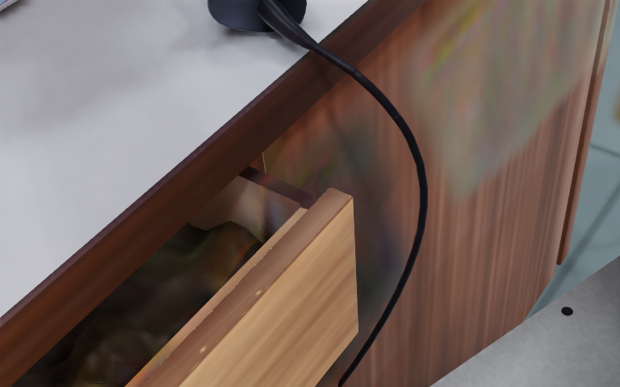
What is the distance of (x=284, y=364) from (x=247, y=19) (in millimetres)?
198

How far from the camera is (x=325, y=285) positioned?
518 mm

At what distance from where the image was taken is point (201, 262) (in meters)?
0.568

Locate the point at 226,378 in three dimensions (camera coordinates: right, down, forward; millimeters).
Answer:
(-42, 94, 458)

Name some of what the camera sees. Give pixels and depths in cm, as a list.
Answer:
- black cable (274, 14): 50.3 cm

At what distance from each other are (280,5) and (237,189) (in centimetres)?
11.4

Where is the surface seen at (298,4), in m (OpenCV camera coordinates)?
(-0.007, -0.107, 0.514)

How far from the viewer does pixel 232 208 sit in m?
0.565

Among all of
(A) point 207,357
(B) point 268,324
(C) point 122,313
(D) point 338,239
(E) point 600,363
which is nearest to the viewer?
(A) point 207,357

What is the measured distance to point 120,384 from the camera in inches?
20.13

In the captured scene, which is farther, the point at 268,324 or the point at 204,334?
the point at 268,324

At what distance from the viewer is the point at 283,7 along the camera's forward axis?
509 mm

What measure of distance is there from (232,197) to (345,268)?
0.274 ft

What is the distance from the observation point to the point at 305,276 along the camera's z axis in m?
0.491

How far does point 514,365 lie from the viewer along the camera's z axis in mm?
730

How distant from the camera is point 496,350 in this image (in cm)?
74.2

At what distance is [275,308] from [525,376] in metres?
0.324

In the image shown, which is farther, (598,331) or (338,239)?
(598,331)
